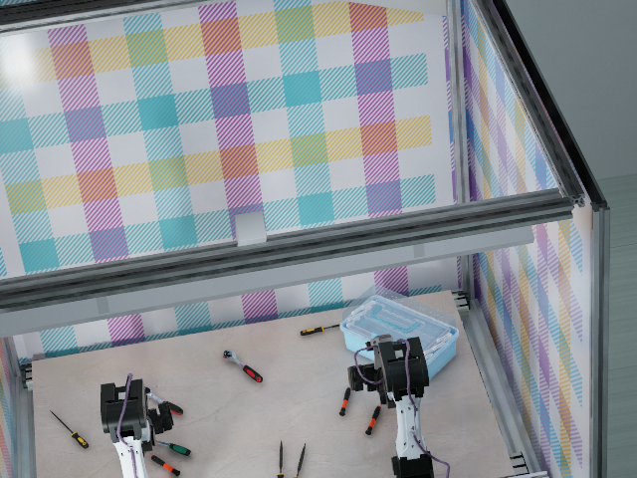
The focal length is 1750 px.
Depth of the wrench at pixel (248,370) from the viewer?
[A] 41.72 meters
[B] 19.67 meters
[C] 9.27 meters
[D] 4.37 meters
D
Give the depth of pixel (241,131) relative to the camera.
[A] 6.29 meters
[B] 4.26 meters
B
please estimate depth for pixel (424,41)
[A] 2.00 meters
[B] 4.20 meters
B
